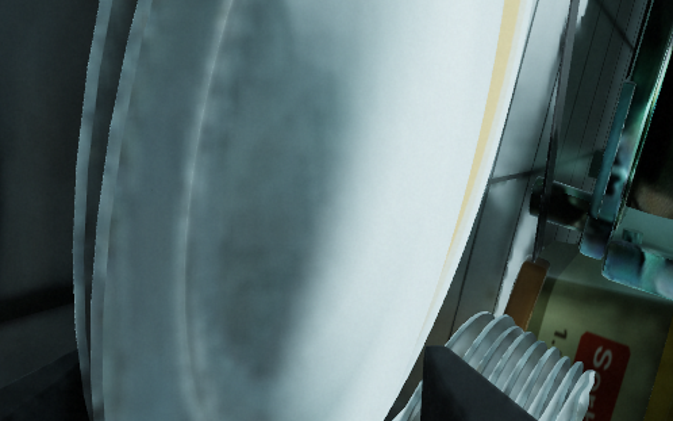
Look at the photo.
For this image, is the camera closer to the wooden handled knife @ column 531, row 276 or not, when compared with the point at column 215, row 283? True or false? False
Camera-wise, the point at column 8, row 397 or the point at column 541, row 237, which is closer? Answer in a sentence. Out of the point at column 8, row 397 and the point at column 541, row 237, closest to the camera is the point at column 8, row 397.
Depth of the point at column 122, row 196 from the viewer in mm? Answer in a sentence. Relative to the camera, the point at column 122, row 196 sits at a depth of 78mm.
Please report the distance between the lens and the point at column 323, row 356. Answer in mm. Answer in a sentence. In this image, the depth of the point at column 323, row 356 is roughly 187mm.
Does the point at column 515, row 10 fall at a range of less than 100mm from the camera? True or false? False
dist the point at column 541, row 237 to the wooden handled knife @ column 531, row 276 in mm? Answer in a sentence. The point at column 541, row 237 and the wooden handled knife @ column 531, row 276 sit about 23mm from each other.
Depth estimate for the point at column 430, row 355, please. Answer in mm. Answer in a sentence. The point at column 430, row 355 has a depth from the camera of 100mm.
